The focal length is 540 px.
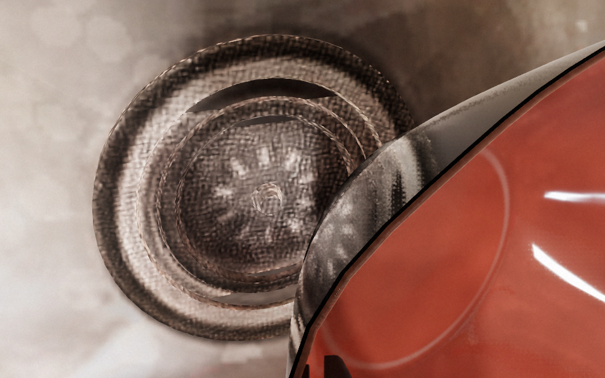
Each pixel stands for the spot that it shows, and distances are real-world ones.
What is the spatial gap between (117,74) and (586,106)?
0.480 ft

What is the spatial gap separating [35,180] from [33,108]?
2.4cm

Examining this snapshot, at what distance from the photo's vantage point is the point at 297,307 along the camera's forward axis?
0.345 ft

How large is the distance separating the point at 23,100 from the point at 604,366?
0.755 ft

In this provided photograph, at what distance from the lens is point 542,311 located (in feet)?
0.721

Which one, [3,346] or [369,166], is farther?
[3,346]

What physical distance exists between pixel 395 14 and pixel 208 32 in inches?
2.52

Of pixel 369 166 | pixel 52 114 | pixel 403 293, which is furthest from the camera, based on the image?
pixel 403 293

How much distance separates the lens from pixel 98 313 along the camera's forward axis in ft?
0.662

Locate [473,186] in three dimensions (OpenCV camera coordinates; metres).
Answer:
(0.060, -0.001, 0.191)

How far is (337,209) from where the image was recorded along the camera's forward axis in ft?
0.420

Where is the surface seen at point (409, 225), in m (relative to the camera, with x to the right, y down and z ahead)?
(0.035, 0.012, 0.179)

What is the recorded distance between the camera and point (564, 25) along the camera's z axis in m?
0.208

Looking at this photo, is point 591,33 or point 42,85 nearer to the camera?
point 42,85

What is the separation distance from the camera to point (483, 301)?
0.222 metres

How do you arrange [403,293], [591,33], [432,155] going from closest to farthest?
[432,155] → [403,293] → [591,33]

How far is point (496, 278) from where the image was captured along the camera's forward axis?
221 millimetres

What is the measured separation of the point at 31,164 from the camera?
6.73 inches

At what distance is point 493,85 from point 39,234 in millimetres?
174

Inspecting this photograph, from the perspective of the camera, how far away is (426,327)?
0.681ft

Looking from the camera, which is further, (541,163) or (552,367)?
(552,367)

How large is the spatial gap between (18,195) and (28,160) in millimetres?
12

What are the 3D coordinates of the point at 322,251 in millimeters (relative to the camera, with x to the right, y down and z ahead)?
(4, 12, 107)
